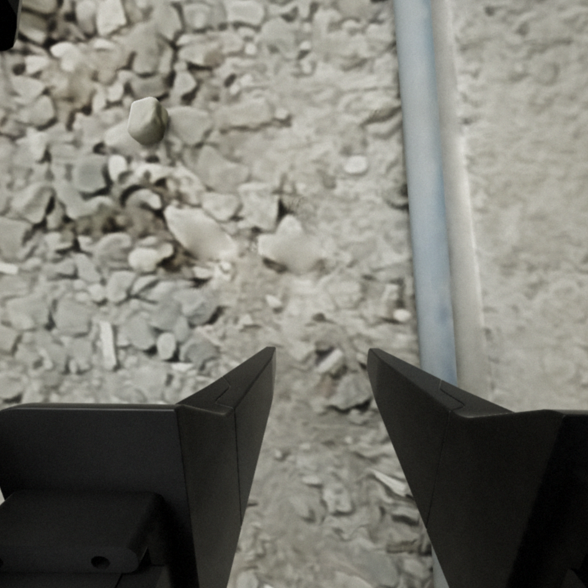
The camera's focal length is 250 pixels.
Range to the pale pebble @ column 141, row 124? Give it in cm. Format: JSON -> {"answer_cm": 16.3}
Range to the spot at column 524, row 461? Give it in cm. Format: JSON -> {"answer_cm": 4.0}
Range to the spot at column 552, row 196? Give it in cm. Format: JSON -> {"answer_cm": 14.3}
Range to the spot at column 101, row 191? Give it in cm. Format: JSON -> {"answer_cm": 18.1}
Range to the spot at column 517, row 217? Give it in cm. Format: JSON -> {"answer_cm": 14.6}
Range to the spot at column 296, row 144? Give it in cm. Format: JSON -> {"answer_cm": 17.1}
